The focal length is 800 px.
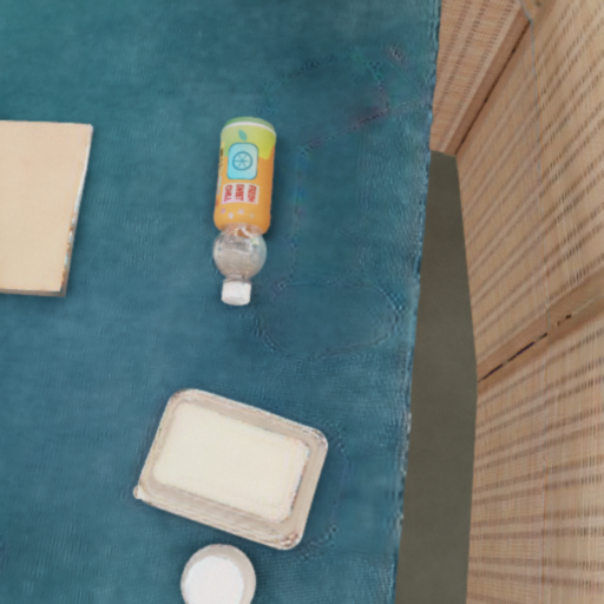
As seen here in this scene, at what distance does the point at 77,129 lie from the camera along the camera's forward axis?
0.922 metres

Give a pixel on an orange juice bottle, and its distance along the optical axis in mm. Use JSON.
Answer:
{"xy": [243, 174], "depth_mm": 861}

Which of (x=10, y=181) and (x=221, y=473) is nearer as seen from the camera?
(x=221, y=473)

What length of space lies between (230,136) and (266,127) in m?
0.040

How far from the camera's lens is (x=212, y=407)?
811 millimetres

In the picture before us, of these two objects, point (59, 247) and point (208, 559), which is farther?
point (59, 247)

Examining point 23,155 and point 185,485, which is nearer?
point 185,485

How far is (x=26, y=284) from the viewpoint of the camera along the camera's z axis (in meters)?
0.854

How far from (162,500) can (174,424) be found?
8.6cm

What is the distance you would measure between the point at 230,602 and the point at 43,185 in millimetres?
494

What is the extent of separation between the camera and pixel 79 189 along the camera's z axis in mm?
900

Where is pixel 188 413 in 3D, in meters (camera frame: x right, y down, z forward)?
(-0.112, 0.110, 0.789)

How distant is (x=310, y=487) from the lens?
32.31 inches

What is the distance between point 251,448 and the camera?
78.2 centimetres

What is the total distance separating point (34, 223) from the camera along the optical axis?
0.880 meters

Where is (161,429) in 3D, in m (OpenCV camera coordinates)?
(-0.147, 0.133, 0.834)

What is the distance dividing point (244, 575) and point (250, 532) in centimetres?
7.3

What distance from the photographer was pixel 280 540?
0.803 meters
